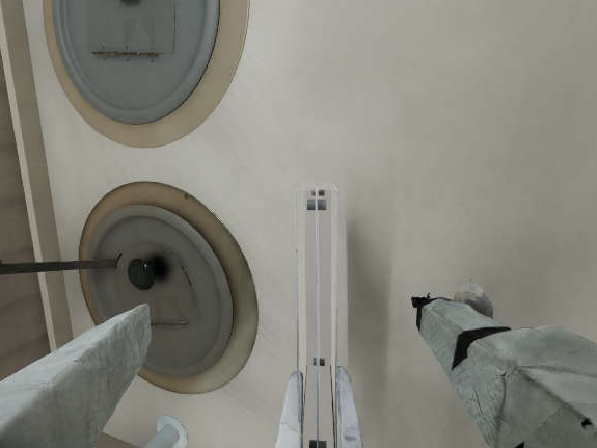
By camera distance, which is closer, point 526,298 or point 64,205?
point 526,298

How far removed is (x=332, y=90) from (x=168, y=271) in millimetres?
300

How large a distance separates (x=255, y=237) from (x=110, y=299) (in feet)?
0.878

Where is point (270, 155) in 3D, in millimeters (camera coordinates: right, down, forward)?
(-31, -74, 354)

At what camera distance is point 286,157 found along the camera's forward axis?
0.348m

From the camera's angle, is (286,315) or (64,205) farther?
(64,205)

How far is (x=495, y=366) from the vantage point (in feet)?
0.222

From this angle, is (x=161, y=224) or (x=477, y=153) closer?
(x=477, y=153)

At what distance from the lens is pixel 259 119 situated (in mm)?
349

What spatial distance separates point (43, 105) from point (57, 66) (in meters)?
0.065

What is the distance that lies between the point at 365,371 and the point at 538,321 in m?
0.172

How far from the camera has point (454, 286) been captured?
0.319 meters

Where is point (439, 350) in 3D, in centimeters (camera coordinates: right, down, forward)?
(3.7, 3.3, 8.9)

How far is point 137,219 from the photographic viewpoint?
0.431 metres

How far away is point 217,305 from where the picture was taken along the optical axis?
415 mm

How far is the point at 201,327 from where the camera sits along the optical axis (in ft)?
1.419

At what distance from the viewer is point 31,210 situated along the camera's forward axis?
0.467 meters
